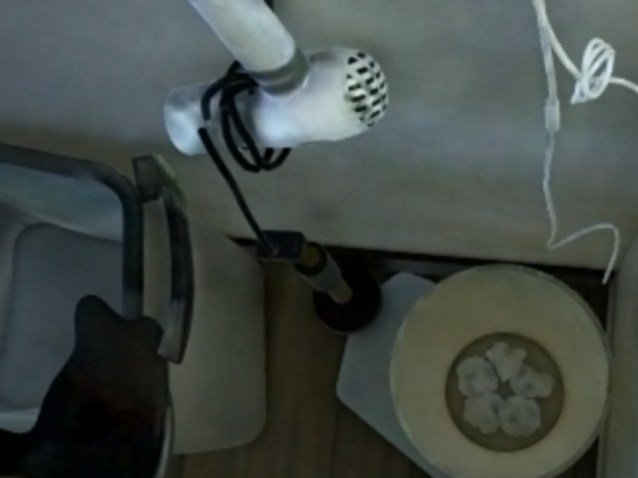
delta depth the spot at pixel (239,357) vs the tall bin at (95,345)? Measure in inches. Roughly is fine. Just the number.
17
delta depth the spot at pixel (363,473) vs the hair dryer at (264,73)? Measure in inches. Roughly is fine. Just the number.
33
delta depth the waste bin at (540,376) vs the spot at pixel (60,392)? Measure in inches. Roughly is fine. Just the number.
19
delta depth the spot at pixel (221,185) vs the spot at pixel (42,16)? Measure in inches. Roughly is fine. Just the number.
17
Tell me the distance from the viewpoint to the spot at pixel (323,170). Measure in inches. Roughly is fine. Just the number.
40
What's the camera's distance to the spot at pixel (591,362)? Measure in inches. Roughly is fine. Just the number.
46
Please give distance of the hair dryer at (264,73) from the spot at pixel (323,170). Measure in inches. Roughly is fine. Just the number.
15
